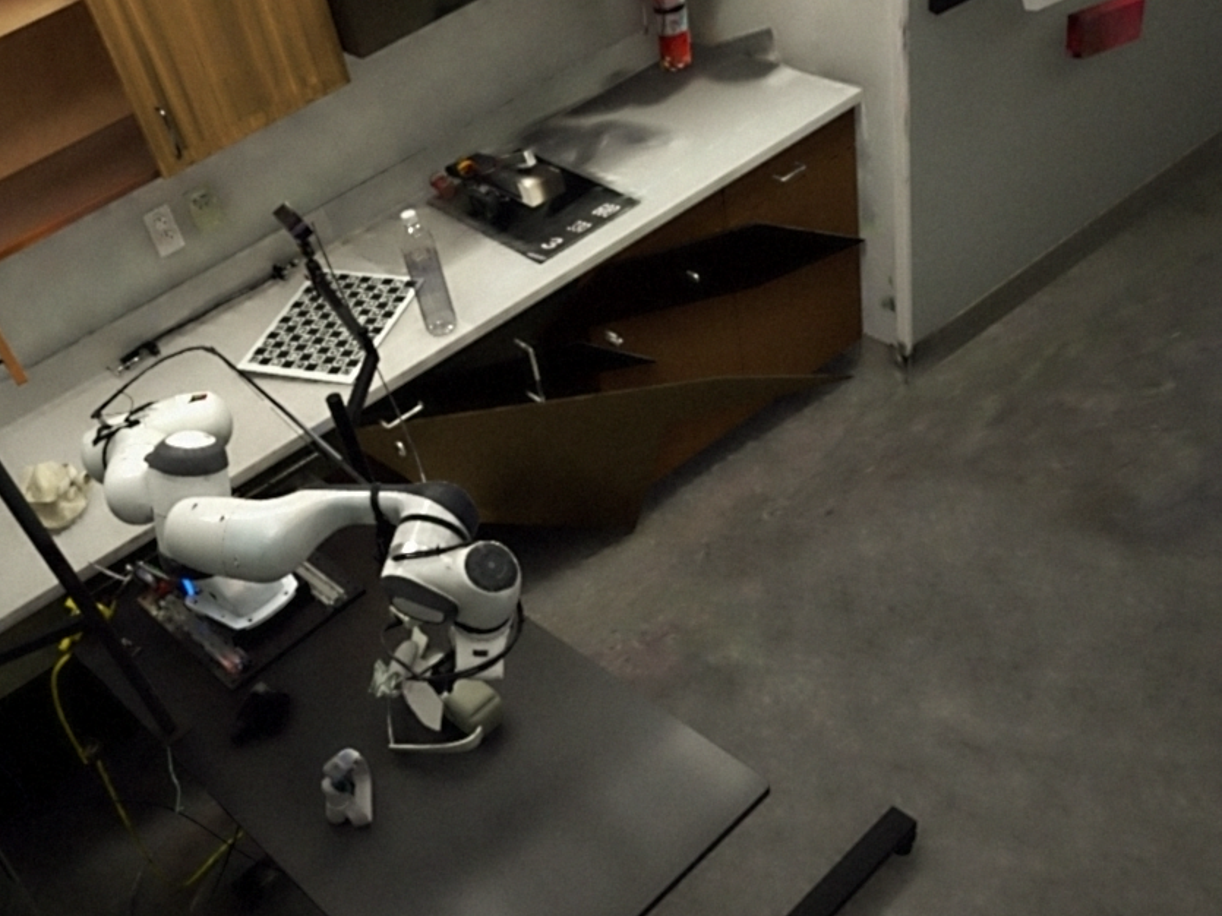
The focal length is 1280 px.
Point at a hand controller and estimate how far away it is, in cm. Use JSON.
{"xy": [338, 766], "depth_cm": 186.9}
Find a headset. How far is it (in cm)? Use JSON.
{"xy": [464, 703], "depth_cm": 197.2}
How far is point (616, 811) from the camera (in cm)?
186.0
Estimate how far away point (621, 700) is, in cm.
200.4
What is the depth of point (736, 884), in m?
2.665
